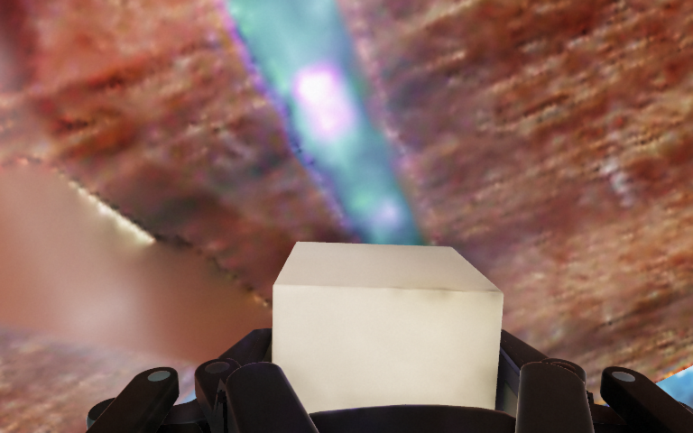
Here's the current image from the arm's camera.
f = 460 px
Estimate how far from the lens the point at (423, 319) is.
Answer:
4.8 inches from the camera.
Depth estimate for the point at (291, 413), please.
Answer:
2.7 inches from the camera.
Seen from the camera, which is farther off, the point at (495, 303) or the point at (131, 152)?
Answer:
The point at (131, 152) is further.
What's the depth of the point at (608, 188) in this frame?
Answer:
Estimated at 7.3 inches.
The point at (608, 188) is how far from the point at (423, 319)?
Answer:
About 4.5 inches.
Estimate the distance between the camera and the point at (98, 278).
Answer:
About 7.6 inches from the camera.
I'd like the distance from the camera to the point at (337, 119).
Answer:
That's 7.2 inches.
